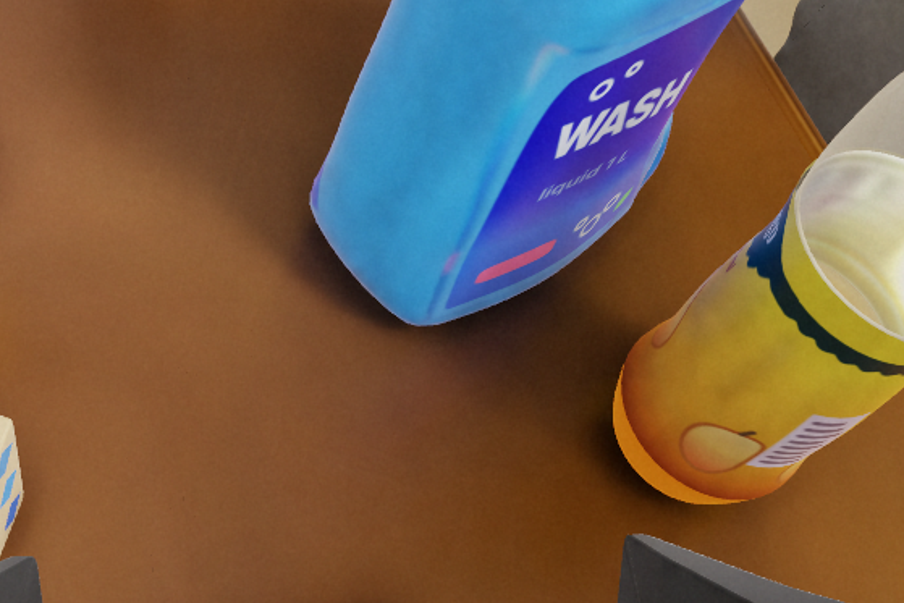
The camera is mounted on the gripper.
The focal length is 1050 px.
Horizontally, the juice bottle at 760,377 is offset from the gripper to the right.
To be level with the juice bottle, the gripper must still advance 16.2 cm.
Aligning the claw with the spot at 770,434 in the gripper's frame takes 12.4 cm right and 5.6 cm down.
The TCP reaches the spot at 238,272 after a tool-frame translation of 4.1 cm left, 2.7 cm down and 24.0 cm forward.
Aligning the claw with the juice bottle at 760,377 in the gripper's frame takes 11.6 cm right and 3.5 cm down.
